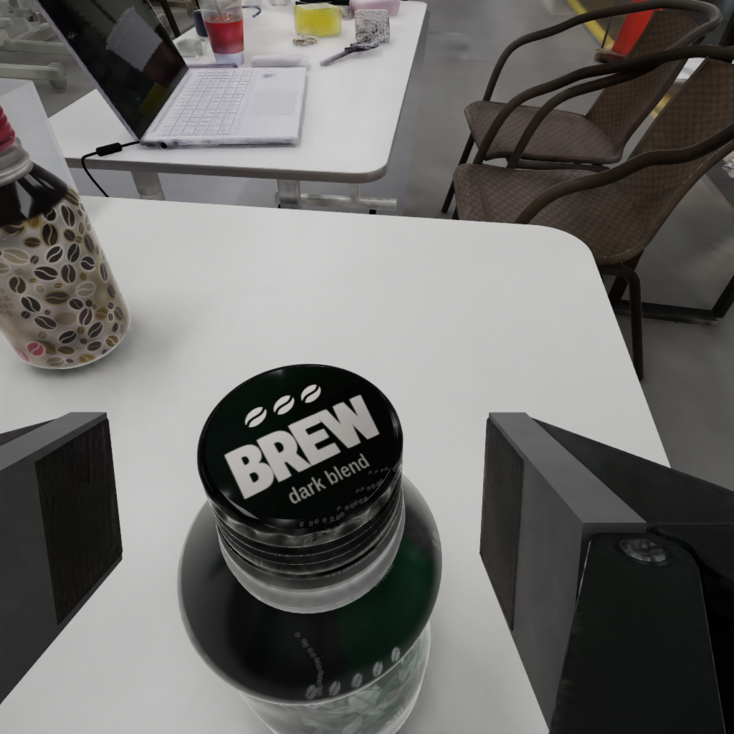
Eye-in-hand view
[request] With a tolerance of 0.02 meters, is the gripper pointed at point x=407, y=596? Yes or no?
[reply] No
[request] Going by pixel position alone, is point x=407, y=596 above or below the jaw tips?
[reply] Below
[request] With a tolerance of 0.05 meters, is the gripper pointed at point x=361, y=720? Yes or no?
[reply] No
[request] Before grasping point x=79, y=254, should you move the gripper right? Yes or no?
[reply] No
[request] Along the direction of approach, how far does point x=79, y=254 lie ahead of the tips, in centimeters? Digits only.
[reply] 16.8
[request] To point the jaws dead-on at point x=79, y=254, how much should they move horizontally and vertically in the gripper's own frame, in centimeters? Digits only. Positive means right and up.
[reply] [-13.2, 4.4]
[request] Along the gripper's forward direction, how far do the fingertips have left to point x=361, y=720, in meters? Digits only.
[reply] 0.029
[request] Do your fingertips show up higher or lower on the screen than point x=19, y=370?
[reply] Lower
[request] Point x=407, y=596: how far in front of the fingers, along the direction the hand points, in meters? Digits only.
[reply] 0.006
